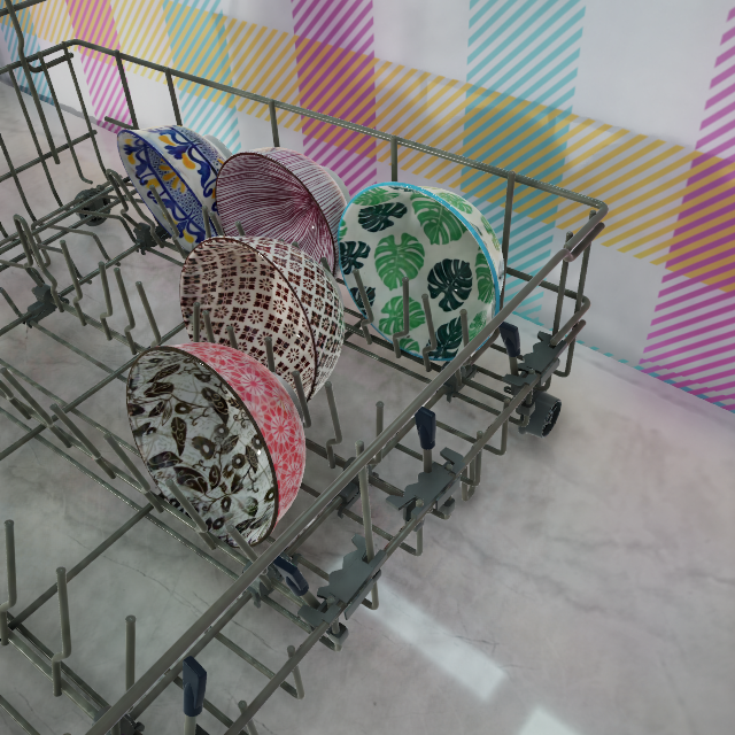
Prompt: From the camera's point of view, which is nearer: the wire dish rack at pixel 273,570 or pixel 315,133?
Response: The wire dish rack at pixel 273,570.

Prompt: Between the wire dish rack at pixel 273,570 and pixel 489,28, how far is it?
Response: 386 mm or so.

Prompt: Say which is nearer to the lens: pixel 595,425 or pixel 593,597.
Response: That would be pixel 593,597.

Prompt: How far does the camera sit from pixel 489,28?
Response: 541 mm.

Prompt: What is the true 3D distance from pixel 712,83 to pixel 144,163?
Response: Roughly 421 mm in a straight line.

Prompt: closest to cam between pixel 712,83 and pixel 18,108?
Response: It's pixel 712,83.

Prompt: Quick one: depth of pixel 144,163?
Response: About 637 mm from the camera.

